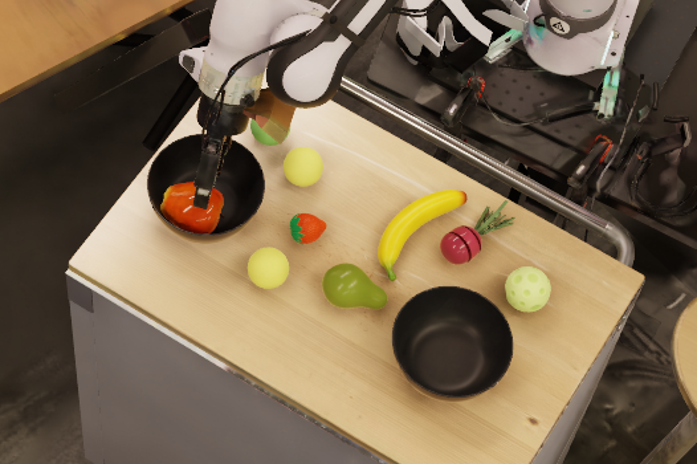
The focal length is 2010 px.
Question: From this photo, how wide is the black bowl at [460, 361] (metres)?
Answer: Looks like 0.17m.

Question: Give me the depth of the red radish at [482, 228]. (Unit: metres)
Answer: Roughly 2.93m from the viewpoint.

